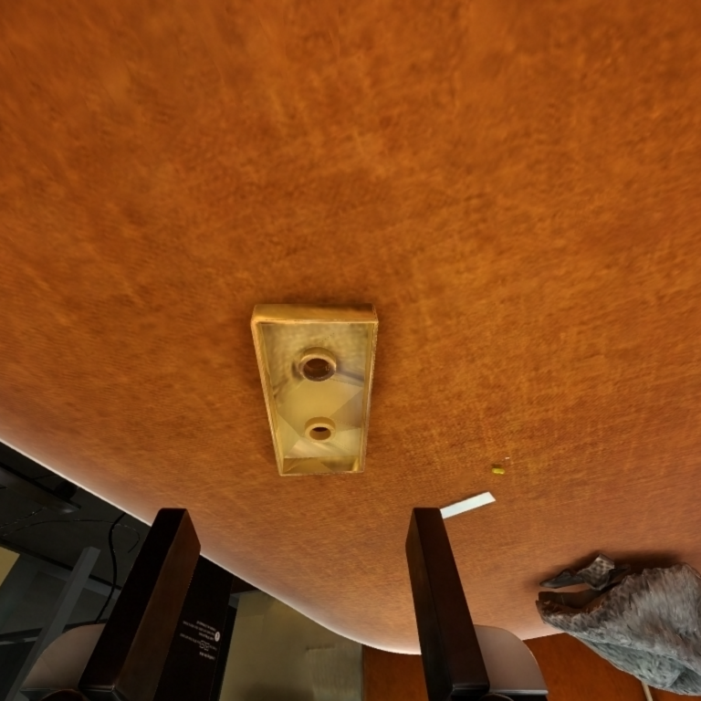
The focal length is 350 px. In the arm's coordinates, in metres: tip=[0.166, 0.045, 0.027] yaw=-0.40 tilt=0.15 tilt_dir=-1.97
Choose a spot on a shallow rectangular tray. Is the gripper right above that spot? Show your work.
Shallow rectangular tray: at (338, 341)
Where the gripper would land: (313, 394)
Gap right in the image ≈ 0.010 m
Gap up in the image ≈ 0.027 m
Image right, in the arm's axes = (cos(yaw), sin(yaw)) = (cos(-0.40), sin(-0.40)) = (0.921, -0.389)
Image up, in the arm's axes = (-sin(yaw), cos(yaw)) = (0.389, 0.921)
Move = gap right × image right + gap up × image up = 0.010 × (0.921, -0.389) + 0.027 × (0.389, 0.921) = (0.020, 0.021) m
Goal = tip + move = (0.166, 0.045) + (0.020, 0.021) = (0.186, 0.066) m
Length of the move = √(0.020² + 0.021²) = 0.029 m
Lined up (within 0.02 m)? 0.029 ≥ 0.02, so no
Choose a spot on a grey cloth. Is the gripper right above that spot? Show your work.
Grey cloth: at (680, 635)
Where the gripper would land: (313, 394)
Gap right in the image ≈ 0.252 m
Gap up in the image ≈ -0.207 m
Image right, in the arm's axes = (cos(yaw), sin(yaw)) = (cos(-0.40), sin(-0.40)) = (0.921, -0.389)
Image up, in the arm's axes = (-sin(yaw), cos(yaw)) = (0.389, 0.921)
Move = gap right × image right + gap up × image up = 0.252 × (0.921, -0.389) + (-0.207) × (0.389, 0.921) = (0.152, -0.289) m
Goal = tip + move = (0.166, 0.045) + (0.152, -0.289) = (0.318, -0.244) m
Length of the move = √(0.152² + (-0.289)²) = 0.327 m
Lined up (within 0.02 m)? 0.327 ≥ 0.02, so no
